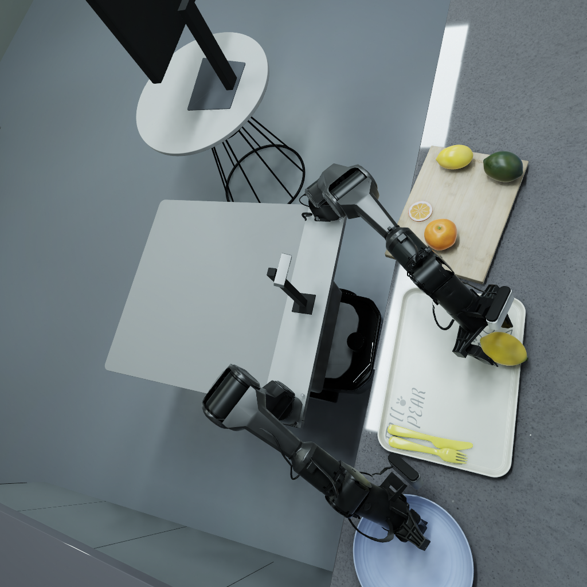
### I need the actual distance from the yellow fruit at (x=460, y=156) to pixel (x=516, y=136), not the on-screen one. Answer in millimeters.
170

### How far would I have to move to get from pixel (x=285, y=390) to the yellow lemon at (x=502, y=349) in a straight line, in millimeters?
468

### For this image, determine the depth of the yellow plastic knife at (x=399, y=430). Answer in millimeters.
928

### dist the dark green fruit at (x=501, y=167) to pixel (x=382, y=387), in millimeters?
563

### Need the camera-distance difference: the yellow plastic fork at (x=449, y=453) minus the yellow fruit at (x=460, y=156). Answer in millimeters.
-161

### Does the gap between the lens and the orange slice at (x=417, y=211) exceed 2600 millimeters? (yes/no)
no

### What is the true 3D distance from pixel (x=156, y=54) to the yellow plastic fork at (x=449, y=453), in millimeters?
1354

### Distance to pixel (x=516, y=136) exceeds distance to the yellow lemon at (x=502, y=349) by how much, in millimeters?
213

